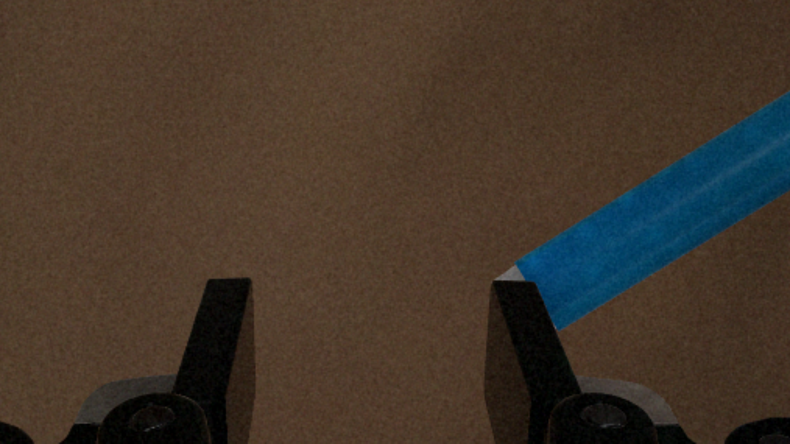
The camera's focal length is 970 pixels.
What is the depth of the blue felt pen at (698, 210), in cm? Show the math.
Real size: about 1.5 cm
Opposite edges: (670, 165), (714, 236)
Size in the image = sqrt((714 - 670)^2 + (236 - 165)^2) = 84 px
Distance = focal length * real size / size in the image = 970 * 1.5 / 84 = 17.3 cm
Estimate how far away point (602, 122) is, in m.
0.348
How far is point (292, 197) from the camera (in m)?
0.348
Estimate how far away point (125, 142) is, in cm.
34.7
